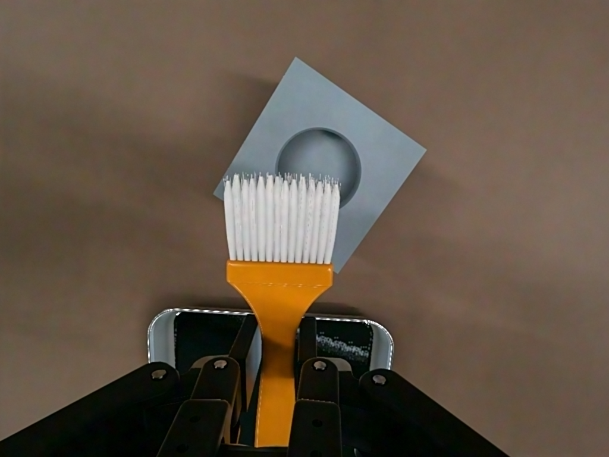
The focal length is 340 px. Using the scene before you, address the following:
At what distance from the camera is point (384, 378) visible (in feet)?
0.343

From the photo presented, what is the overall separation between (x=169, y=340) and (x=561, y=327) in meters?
0.351

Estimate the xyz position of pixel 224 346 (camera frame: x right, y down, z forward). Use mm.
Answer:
(-73, 107, 310)

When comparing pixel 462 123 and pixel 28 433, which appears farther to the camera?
pixel 462 123

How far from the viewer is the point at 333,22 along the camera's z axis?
0.255 m

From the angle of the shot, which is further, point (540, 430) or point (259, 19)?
point (540, 430)

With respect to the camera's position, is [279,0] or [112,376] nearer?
[279,0]

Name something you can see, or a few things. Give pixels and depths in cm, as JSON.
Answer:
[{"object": "brush", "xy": [280, 240], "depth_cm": 13.6}]

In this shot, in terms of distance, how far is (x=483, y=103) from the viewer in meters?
0.266

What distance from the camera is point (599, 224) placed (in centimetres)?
28.5

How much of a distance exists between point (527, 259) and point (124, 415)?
1.025 feet

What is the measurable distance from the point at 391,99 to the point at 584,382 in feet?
1.031

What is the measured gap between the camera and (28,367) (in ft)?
1.049

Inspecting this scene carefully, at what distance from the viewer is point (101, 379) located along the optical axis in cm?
32.2

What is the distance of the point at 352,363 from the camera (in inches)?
12.28

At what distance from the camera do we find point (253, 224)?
13.4 cm

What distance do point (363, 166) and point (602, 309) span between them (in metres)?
0.273

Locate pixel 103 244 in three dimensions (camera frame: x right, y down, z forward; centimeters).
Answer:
(-17.3, 1.4, 29.3)
